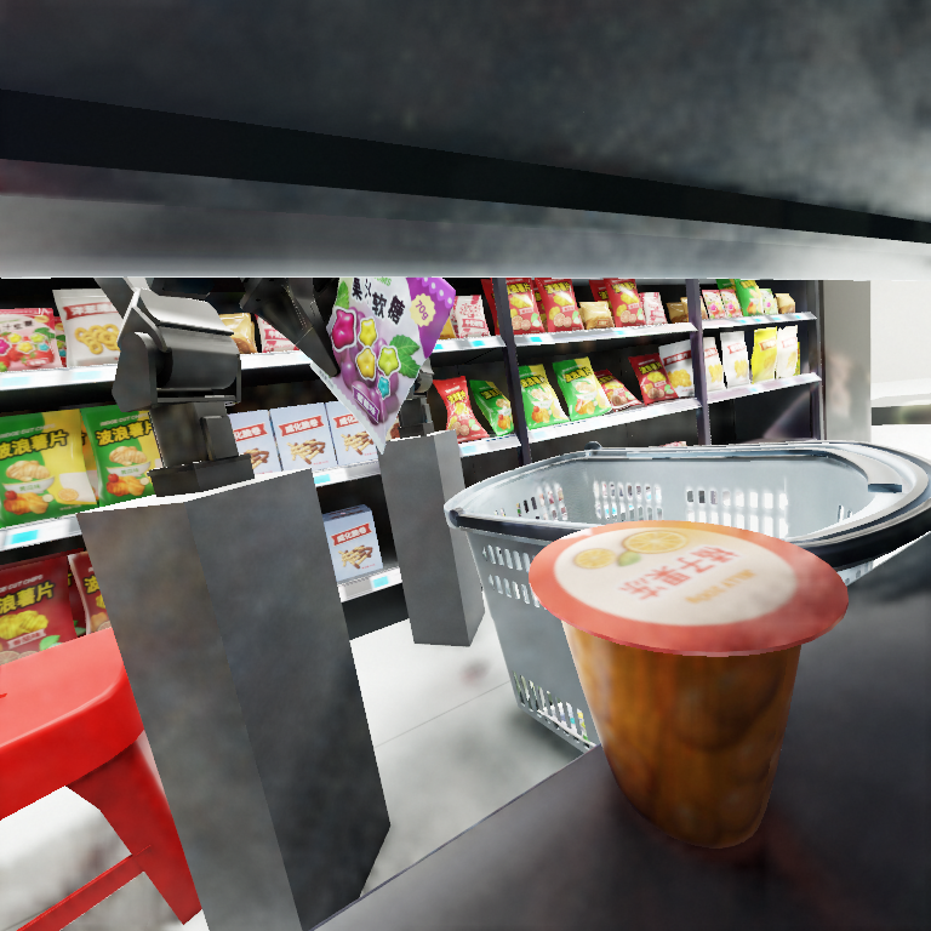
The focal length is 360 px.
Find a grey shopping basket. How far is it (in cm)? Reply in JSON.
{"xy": [830, 468], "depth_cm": 43.9}
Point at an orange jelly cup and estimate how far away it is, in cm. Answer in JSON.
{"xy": [695, 598], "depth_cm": 10.3}
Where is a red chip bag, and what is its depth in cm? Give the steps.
Location: (656, 388)
Endpoints: (645, 353), (662, 400)
Span in pixels = √((662 − 645)² + (400 − 353)²) = 50 px
Real span ≈ 20.9 cm
Distance from the camera = focal length × real span ÷ span in pixels = 360 × 20.9 ÷ 50 = 150.5 cm
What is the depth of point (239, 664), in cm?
30.5
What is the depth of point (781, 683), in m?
0.097
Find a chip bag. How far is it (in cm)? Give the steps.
Location: (777, 358)
Endpoints: (774, 327), (774, 380)
Span in pixels = 380 − 327 = 53 px
Real span ≈ 22.0 cm
Distance from the camera = focal length × real span ÷ span in pixels = 360 × 22.0 ÷ 53 = 149.4 cm
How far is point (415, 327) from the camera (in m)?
0.218
